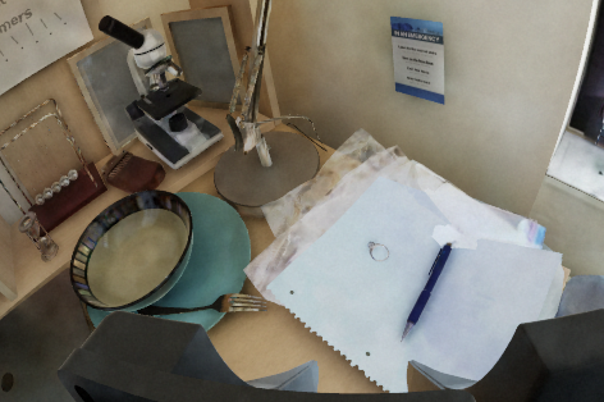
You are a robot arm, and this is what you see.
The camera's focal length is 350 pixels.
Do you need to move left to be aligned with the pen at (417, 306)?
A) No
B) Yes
A
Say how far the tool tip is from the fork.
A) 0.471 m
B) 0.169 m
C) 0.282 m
C
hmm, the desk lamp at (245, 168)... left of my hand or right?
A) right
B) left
B
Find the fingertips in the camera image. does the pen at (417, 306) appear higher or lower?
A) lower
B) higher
B
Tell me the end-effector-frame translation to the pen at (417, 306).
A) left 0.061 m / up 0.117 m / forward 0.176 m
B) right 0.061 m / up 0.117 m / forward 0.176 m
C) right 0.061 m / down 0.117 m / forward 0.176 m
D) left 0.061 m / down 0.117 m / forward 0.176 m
C
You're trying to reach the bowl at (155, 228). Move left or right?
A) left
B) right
A
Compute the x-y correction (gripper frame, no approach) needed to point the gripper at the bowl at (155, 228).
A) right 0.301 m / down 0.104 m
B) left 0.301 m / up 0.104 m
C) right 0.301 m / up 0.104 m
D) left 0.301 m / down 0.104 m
D
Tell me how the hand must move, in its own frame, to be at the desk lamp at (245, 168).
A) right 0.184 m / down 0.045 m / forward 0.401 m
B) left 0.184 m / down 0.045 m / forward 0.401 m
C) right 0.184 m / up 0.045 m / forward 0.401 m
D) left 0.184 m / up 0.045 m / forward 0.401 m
B
